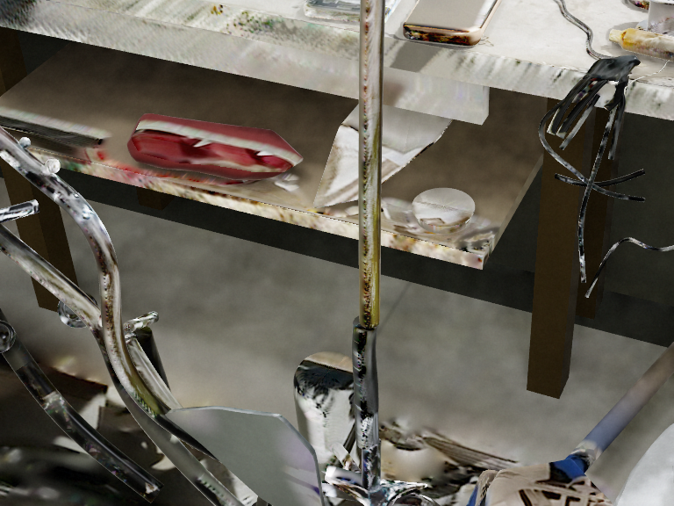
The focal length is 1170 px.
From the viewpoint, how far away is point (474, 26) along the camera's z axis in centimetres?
102.8

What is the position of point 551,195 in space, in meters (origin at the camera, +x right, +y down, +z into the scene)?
(0.234, -0.063, 1.276)

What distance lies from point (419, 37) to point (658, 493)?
434 mm

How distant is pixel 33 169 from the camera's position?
106.6cm

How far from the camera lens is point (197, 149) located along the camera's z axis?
47.82 inches

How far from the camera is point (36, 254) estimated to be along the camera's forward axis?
115.1 cm

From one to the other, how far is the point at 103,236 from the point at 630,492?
20.04 inches

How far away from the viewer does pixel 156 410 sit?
1168 mm

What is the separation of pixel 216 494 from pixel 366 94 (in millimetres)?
482

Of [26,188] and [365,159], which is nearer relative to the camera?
[365,159]

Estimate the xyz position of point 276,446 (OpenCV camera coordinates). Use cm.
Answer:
(-5.7, 18.3, 110.9)

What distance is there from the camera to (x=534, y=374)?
1446 millimetres

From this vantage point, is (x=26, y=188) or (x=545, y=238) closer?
(x=545, y=238)

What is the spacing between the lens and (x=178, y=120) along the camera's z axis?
4.143 feet

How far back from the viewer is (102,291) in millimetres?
1093

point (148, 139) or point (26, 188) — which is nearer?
point (148, 139)

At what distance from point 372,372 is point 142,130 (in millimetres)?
365
